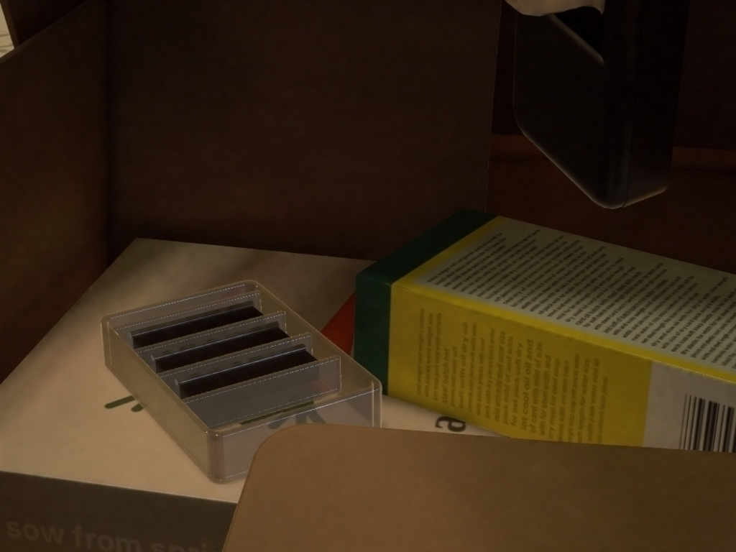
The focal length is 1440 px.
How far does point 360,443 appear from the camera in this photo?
13.3 cm

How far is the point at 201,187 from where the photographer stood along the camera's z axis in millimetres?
385

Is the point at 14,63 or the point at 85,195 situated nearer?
the point at 14,63

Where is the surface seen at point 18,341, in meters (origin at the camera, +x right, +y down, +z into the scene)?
(-0.084, 0.016, 0.346)

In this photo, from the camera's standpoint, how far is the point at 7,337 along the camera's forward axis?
0.339 m

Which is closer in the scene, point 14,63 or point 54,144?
point 14,63

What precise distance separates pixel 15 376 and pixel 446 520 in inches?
8.19

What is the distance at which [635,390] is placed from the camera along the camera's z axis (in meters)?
0.274

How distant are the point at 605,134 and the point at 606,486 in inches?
1.63

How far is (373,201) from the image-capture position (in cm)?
38.7

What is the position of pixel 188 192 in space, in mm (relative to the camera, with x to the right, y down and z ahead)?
(-48, -22, 386)

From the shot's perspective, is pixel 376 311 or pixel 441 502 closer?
pixel 441 502

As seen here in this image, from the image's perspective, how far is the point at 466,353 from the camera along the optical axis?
294 millimetres

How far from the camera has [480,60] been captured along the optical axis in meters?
0.364

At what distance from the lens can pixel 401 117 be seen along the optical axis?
37.3 centimetres

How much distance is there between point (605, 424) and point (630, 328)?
0.063ft

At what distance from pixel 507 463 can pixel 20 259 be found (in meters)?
0.229
